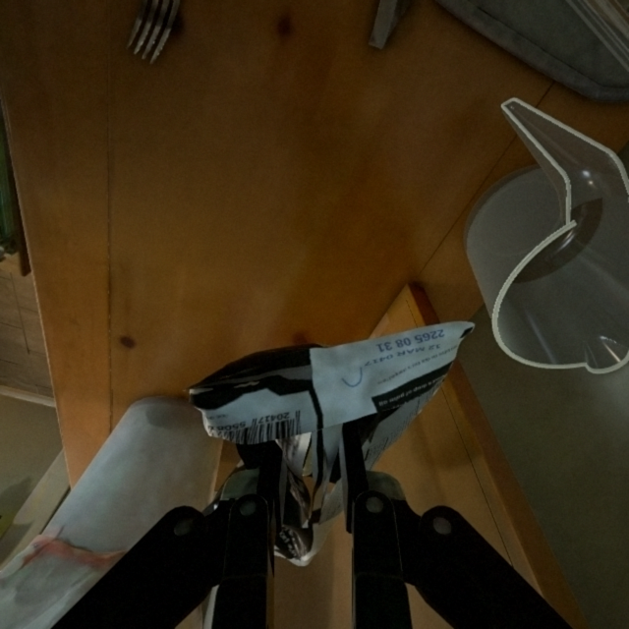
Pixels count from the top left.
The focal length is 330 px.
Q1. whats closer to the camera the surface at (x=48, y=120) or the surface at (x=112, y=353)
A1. surface at (x=48, y=120)

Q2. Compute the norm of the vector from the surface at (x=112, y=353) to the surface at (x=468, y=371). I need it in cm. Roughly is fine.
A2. 46

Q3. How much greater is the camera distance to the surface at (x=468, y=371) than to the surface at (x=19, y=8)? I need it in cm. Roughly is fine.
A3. 18

